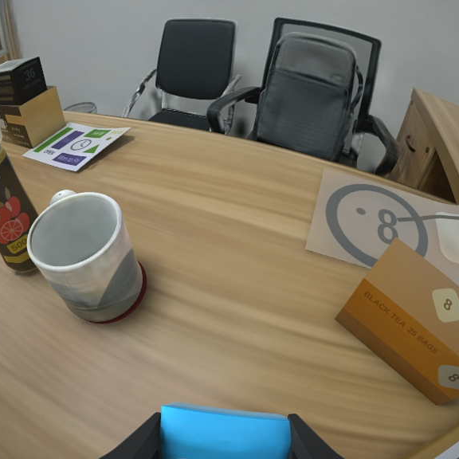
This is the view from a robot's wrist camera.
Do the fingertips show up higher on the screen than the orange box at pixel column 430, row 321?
No

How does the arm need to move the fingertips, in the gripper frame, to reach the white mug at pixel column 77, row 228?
Left by 6.1 inches, up by 1.7 inches, forward by 7.5 inches

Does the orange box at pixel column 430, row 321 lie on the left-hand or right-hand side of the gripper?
Right

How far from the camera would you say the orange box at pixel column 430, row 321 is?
Roughly 7.5 inches

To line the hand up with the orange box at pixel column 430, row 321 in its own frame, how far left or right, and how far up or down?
Right by 6.4 inches, down by 0.7 inches

